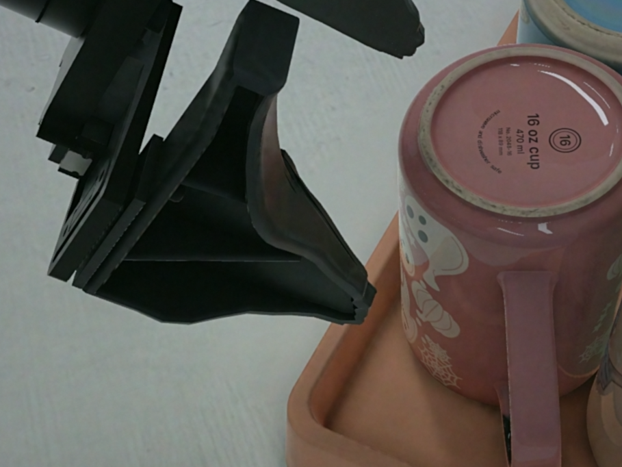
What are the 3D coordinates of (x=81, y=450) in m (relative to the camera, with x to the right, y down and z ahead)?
(-0.094, 0.089, 0.531)

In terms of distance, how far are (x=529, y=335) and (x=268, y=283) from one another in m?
0.12

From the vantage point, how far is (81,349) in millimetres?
560

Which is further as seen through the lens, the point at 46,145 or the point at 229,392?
the point at 46,145

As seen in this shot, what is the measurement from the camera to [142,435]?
0.53m

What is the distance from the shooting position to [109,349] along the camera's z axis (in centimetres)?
55.8

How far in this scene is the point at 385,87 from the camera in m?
0.63

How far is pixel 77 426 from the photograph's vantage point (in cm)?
53.8

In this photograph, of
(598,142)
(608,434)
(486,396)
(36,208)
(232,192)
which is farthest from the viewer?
(36,208)

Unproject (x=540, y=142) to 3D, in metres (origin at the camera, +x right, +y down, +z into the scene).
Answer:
(0.077, -0.030, 0.434)

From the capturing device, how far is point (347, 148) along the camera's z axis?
612mm

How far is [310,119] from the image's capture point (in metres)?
0.62

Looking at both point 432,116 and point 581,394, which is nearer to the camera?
point 432,116

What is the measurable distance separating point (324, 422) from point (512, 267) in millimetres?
120

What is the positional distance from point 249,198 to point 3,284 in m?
0.33

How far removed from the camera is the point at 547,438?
1.443 ft

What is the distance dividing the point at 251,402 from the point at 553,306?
0.491ft
